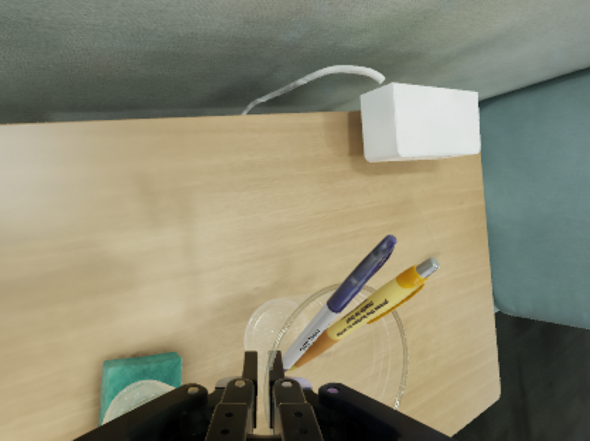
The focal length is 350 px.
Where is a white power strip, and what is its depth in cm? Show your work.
Location: (437, 132)
Endpoints: (418, 84), (422, 159)
Size in the image = √((422 - 418)² + (159 - 84)²) = 75 px
Actual size ≈ 7.3 cm
Distance = focal length × actual size / size in the image = 350 × 7.3 / 75 = 34.1 cm
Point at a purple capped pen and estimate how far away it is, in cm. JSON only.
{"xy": [334, 303], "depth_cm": 18.1}
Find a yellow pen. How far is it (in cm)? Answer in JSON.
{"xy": [382, 307], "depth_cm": 18.6}
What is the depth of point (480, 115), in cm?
97.2
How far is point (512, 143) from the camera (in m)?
0.913
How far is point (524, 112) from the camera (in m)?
0.887
